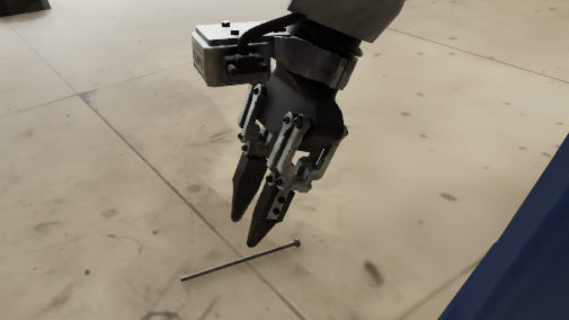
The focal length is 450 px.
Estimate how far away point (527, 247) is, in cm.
12.0
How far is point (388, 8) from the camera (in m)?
0.263
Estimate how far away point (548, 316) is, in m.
0.140
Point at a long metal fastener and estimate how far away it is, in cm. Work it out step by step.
Pixel: (296, 241)
Edge pixels: (183, 281), (299, 242)
Size in the image = sqrt((299 - 183)^2 + (281 - 242)^2) = 122 px
Physical size ≈ 10.9 cm
Depth = focal length * physical size / size in the image = 450 * 10.9 / 122 = 40.2 cm
